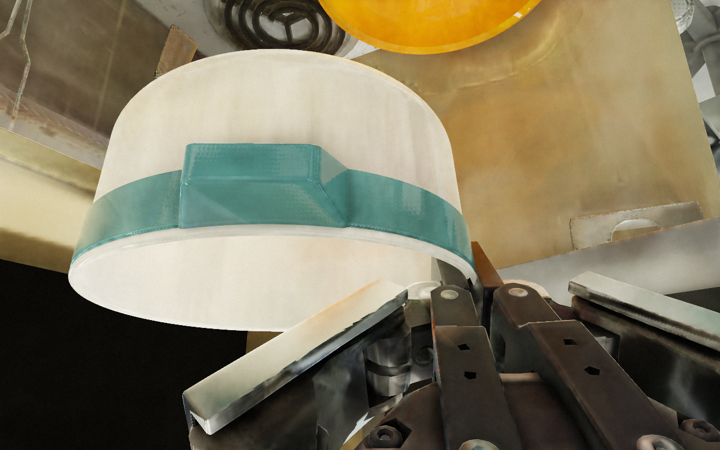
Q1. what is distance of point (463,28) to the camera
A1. 14.2 in

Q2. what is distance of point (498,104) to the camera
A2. 14.7 in

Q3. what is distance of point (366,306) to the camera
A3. 4.4 in

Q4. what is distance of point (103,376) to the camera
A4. 11.9 in

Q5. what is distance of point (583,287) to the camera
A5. 4.6 in

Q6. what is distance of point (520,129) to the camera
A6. 14.1 in

